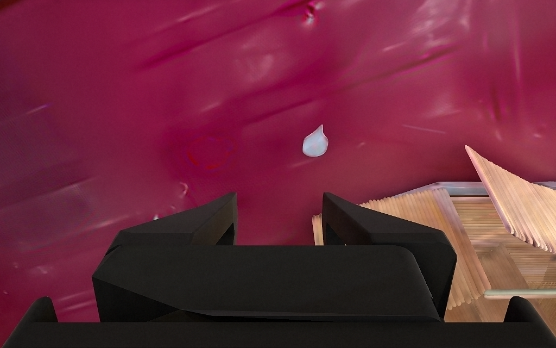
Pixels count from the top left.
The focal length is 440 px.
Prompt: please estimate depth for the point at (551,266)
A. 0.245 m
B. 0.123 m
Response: A

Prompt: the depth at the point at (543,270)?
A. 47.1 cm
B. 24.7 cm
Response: B

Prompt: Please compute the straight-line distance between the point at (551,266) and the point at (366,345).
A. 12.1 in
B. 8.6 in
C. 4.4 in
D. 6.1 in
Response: B

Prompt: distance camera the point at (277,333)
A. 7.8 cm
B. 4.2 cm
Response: A

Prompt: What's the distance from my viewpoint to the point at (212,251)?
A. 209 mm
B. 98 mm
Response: B

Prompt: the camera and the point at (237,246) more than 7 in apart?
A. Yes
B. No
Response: B

